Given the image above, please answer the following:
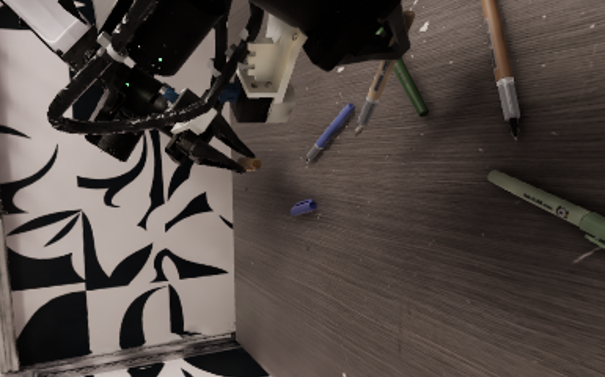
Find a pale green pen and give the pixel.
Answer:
(530, 193)

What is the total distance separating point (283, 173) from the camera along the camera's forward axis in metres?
0.73

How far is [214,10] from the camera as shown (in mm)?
302

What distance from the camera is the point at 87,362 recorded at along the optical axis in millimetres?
846

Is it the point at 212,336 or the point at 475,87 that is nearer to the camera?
the point at 475,87

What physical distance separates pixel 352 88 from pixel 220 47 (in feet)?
0.79

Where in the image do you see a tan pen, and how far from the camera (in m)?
(377, 84), 0.431 m

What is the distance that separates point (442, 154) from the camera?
17.93 inches

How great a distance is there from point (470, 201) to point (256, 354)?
58.2 centimetres

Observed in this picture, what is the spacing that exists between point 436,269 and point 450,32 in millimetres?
216

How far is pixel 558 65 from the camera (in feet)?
1.19

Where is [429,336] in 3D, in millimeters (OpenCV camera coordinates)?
(121, 148, 478)

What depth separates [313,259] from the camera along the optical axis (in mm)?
666

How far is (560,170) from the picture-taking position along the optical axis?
363mm

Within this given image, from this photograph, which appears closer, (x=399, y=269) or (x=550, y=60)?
(x=550, y=60)

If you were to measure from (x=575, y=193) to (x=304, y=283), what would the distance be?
410mm

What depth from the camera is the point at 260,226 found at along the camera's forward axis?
822mm

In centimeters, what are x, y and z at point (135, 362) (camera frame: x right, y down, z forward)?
(-34.3, 35.6, 89.4)

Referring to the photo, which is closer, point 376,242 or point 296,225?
point 376,242
